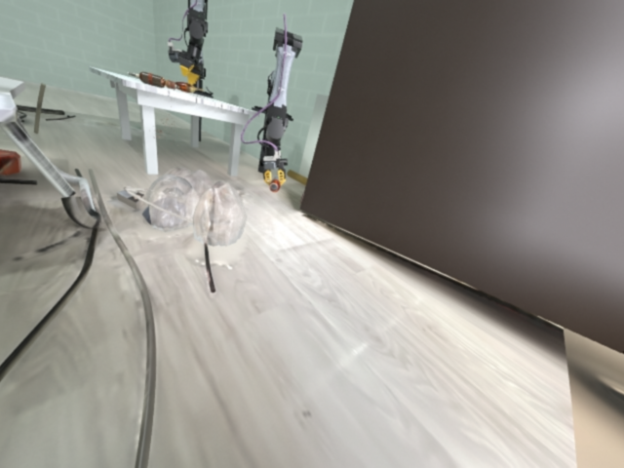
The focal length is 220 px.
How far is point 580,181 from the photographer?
1.837ft

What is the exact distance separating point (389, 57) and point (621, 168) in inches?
23.12

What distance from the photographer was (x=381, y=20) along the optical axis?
591 millimetres

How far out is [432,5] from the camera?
54.8cm

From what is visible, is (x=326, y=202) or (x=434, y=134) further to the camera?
(x=326, y=202)

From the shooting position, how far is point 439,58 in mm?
576

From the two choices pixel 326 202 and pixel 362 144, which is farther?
pixel 326 202

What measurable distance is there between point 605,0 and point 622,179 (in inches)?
14.25

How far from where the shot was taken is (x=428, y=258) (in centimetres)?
74.9

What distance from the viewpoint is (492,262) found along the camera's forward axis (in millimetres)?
684

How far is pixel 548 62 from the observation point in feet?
1.69

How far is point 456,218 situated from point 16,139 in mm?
977

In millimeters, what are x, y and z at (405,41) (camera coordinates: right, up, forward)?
(239, 507, 588)

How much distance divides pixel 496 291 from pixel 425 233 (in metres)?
0.27

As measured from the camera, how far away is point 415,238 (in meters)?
0.74

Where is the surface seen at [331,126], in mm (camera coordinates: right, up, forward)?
(57, 358, 725)

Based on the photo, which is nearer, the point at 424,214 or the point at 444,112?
the point at 444,112

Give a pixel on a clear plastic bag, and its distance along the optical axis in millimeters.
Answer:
[166, 202], 533 millimeters
